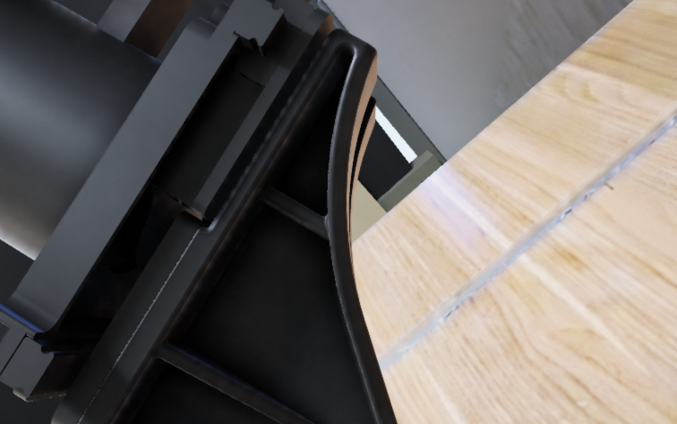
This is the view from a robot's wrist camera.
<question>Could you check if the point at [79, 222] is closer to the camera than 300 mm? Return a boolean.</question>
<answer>true</answer>
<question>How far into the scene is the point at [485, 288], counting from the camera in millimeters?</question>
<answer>~573 mm</answer>
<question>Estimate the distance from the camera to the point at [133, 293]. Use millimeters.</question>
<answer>~149 mm</answer>
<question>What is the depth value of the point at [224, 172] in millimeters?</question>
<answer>~150 mm</answer>
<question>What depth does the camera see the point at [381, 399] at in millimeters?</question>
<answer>~160 mm</answer>
